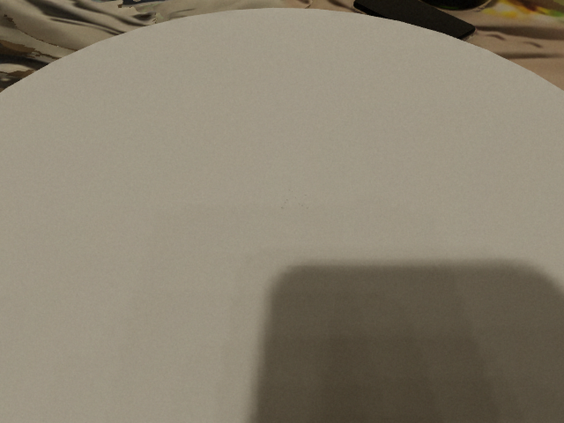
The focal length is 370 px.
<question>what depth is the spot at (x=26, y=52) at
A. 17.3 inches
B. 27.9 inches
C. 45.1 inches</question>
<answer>A.</answer>
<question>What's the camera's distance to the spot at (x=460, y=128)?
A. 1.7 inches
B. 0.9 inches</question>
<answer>A.</answer>
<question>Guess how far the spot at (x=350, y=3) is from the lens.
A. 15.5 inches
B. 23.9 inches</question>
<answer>B.</answer>
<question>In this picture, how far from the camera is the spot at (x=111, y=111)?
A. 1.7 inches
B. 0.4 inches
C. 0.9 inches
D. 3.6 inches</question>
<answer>A.</answer>
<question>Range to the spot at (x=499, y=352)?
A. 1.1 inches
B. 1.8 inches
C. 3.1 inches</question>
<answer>A.</answer>
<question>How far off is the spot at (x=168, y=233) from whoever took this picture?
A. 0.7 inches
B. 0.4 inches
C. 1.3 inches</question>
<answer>C.</answer>
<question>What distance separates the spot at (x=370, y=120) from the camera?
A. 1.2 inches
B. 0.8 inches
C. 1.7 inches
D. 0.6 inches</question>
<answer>C.</answer>
